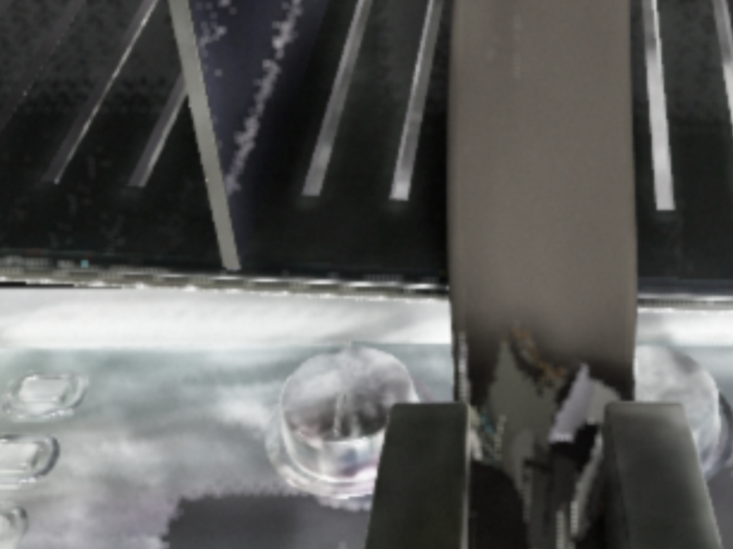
Input: which of pixel (x=232, y=168) and pixel (x=72, y=366) does the camera see from farther away
Output: pixel (x=72, y=366)
Input: What's the distance between pixel (x=368, y=340) and pixel (x=53, y=447) in millimetres?
Output: 65
Input: Which is the closer of the two, pixel (x=578, y=10) or pixel (x=368, y=340)?
Output: pixel (x=578, y=10)
Input: How far is pixel (x=578, y=10) located from pixel (x=550, y=34) in millimetres?
Output: 5
Input: I want to know how far pixel (x=550, y=34) is from the camera. Answer in millimetres.
Output: 121
Input: how far away is pixel (x=53, y=447) from the camera in this shot
Answer in millimetres.
Output: 225
